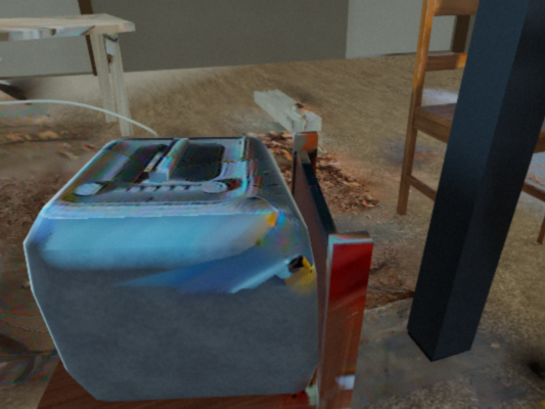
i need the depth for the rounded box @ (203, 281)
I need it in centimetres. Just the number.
46.6

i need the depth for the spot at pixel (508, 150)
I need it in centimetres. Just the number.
79.0

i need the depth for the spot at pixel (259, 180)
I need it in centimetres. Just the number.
51.6

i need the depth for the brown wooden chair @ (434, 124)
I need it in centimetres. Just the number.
140.7

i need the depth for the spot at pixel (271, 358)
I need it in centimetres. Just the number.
52.1

